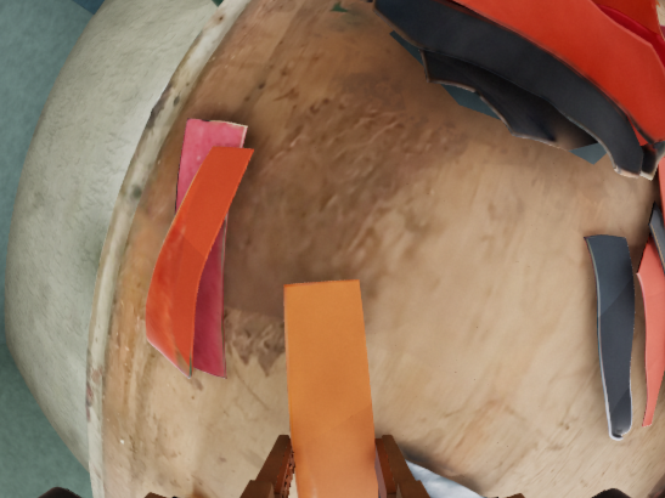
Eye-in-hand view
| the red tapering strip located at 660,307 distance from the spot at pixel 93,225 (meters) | 1.81 |
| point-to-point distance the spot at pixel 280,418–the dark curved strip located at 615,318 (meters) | 0.20 |
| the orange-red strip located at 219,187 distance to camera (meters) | 0.14 |
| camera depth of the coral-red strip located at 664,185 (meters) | 0.09 |
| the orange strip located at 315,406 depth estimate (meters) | 0.10 |
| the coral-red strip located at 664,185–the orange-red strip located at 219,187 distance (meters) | 0.26 |
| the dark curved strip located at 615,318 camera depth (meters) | 0.10 |
